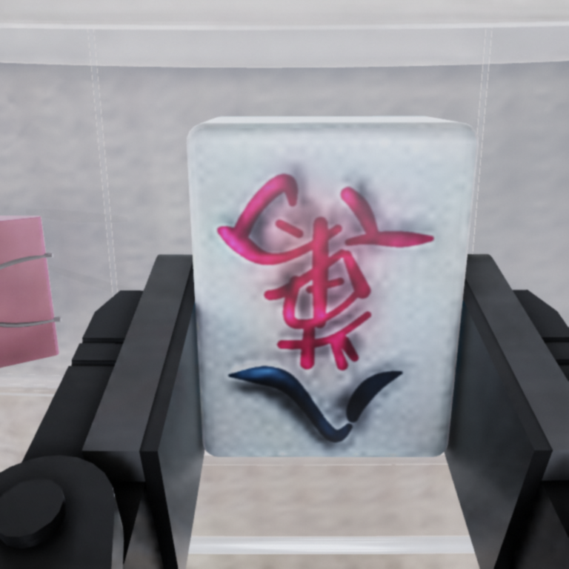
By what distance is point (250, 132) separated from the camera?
0.205 feet

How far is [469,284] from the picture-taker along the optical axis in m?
0.072

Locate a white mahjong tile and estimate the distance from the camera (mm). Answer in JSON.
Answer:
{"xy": [347, 365], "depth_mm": 71}

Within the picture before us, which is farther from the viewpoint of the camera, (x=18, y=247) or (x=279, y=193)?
(x=18, y=247)

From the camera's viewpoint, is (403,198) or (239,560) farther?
(239,560)

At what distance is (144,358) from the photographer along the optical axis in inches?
2.38

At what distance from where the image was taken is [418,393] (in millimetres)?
72

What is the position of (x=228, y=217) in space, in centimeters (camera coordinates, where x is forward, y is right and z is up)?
(6.5, -0.6, 0.8)

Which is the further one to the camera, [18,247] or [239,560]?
[239,560]

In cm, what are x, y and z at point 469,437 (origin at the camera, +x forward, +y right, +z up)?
(6.8, 2.2, -1.8)

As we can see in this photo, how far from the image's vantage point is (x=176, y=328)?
65mm

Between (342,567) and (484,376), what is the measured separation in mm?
118

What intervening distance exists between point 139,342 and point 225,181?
0.065ft

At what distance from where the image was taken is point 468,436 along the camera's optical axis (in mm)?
68

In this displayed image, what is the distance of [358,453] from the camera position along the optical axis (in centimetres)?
7.5

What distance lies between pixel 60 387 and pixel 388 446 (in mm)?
40

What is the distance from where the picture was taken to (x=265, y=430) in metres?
0.074
